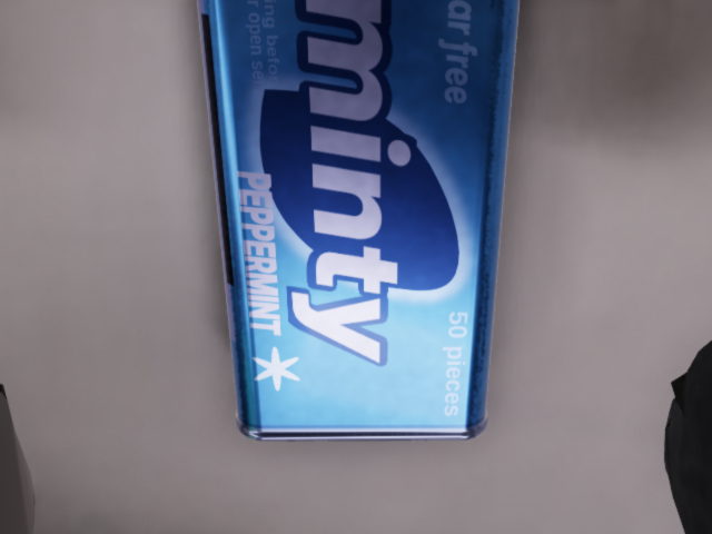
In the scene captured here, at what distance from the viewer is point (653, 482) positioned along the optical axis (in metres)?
0.158

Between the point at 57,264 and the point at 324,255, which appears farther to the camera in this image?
the point at 57,264

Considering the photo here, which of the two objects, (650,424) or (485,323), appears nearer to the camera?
(485,323)

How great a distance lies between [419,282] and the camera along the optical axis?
11.8 centimetres

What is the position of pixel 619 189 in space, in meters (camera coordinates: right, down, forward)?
(0.040, -0.012, 0.129)

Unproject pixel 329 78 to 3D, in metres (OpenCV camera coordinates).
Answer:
(-0.003, -0.023, 0.104)

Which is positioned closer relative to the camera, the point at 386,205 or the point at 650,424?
the point at 386,205

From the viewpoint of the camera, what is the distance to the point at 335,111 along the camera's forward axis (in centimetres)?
10.6

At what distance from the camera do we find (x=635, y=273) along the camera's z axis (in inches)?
5.37

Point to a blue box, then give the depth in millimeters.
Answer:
(358, 126), 107 millimeters

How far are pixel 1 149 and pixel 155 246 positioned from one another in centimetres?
2.6

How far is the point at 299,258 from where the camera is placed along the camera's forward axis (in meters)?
0.116

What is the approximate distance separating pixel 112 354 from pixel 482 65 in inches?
3.17

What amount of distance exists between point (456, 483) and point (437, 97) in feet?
0.268

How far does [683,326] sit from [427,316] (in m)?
0.049

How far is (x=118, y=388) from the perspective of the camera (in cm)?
14.9

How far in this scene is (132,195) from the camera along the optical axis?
0.428 ft

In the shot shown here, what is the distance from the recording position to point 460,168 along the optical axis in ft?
0.360
